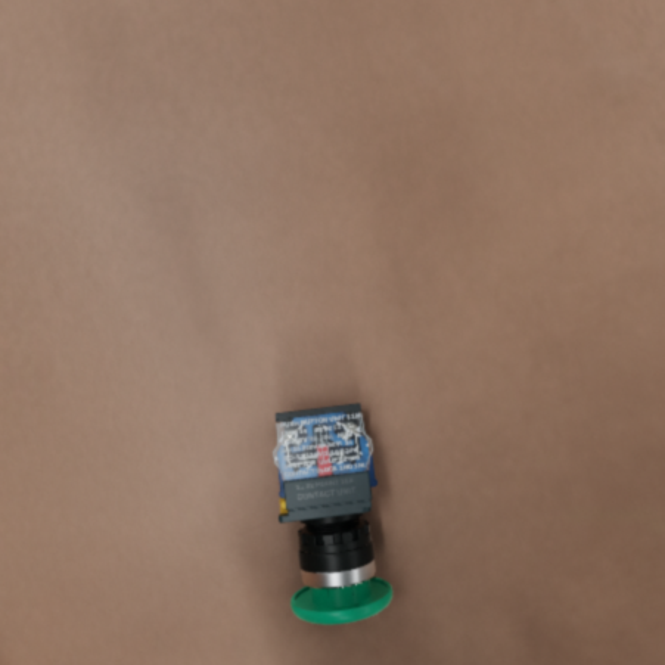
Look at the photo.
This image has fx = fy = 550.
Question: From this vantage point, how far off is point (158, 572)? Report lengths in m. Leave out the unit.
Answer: 0.23

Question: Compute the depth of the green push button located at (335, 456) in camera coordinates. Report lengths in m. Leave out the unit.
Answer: 0.20

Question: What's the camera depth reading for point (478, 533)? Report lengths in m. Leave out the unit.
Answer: 0.23

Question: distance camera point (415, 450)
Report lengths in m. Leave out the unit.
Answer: 0.23

